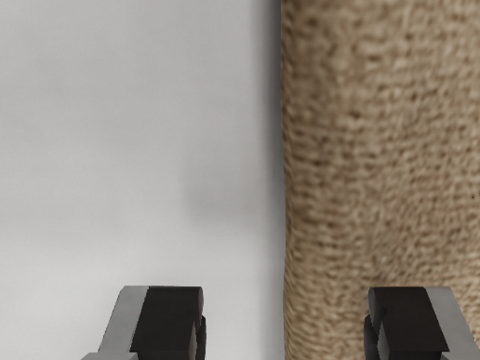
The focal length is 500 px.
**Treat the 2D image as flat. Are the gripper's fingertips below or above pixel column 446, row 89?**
below

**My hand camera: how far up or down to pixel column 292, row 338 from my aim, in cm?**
down 2.2 cm

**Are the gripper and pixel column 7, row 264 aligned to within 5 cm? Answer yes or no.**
no

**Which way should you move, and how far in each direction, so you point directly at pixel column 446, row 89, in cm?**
right 2.9 cm, up 4.1 cm

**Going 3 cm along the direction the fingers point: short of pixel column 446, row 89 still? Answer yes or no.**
no

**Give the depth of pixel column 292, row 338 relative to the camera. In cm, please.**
12.1 cm

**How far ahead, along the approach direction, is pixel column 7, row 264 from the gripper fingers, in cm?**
1.7 cm

